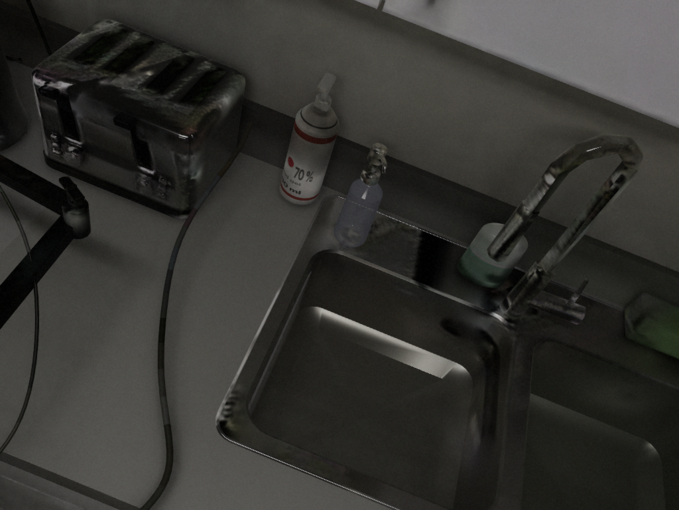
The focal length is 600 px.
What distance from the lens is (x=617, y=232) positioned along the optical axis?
1029 millimetres

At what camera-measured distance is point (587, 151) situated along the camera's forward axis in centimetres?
72.4

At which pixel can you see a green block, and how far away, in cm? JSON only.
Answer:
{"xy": [644, 318], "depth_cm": 102.1}

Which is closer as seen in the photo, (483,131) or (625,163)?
(625,163)

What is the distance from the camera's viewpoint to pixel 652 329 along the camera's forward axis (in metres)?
1.024

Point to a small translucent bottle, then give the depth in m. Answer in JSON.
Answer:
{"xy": [356, 201], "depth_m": 0.961}

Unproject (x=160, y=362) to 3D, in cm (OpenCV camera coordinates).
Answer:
(-22.9, 13.7, 76.6)

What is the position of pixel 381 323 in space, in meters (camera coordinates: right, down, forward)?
(0.079, 0.129, 1.123)

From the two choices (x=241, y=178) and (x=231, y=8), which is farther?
(x=241, y=178)

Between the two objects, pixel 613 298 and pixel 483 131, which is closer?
pixel 483 131

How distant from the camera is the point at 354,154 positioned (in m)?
1.054

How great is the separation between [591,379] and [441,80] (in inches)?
23.01

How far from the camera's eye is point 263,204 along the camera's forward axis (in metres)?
1.057

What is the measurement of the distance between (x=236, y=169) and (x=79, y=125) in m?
0.283

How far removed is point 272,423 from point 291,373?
100 millimetres

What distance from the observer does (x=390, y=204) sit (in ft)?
3.637

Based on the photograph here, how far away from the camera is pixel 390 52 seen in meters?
0.923

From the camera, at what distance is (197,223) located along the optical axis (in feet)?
3.257

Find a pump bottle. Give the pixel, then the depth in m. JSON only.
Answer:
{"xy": [306, 187], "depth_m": 1.041}

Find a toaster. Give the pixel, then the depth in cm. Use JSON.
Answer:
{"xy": [125, 97], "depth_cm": 88.1}

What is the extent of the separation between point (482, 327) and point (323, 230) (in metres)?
0.326
